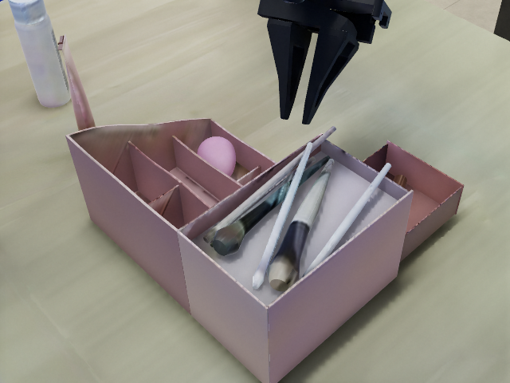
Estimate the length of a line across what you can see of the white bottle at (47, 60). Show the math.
Actual size ≈ 3.9 cm
Opposite edges: (28, 66), (61, 56)
Size in the image = sqrt((61 - 28)^2 + (66 - 56)^2) = 34 px
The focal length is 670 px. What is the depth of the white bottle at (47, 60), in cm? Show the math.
Depth = focal length * actual size / size in the image = 670 * 3.9 / 34 = 76.9 cm
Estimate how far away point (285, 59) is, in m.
0.510
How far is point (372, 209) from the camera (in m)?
0.546
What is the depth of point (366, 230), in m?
0.509
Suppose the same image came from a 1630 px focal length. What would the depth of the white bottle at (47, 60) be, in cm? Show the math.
Depth = focal length * actual size / size in the image = 1630 * 3.9 / 34 = 187.0 cm
